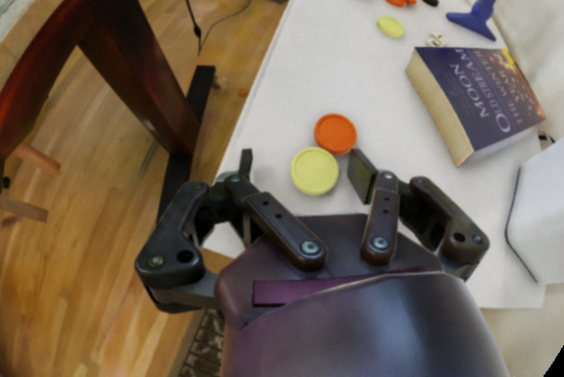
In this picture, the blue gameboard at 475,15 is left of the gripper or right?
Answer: right
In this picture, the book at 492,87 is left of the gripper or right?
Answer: right
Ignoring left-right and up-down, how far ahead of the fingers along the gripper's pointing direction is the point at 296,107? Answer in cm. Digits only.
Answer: 3.5
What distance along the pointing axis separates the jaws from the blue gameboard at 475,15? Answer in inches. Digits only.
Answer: 5.2
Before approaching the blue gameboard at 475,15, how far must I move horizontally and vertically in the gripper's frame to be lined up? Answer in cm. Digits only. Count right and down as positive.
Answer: (27.7, -16.6)
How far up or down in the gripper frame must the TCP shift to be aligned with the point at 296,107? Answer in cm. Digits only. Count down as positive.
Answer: -2.6
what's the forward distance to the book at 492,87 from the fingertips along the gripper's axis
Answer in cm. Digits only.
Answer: 2.7
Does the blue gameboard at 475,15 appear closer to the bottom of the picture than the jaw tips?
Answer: no
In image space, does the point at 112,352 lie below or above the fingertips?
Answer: below
